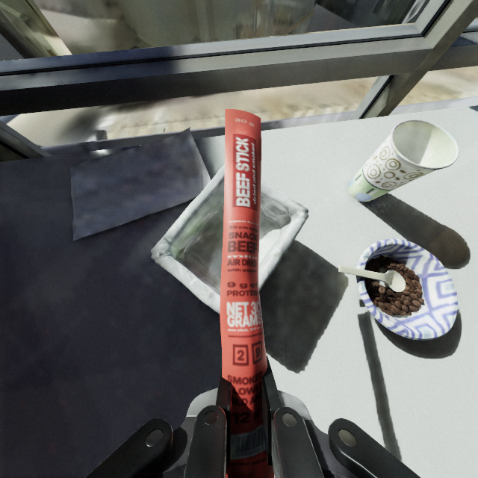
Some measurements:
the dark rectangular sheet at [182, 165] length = 279mm.
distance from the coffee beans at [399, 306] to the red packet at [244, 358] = 318mm.
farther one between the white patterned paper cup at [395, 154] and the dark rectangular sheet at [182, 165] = The dark rectangular sheet.
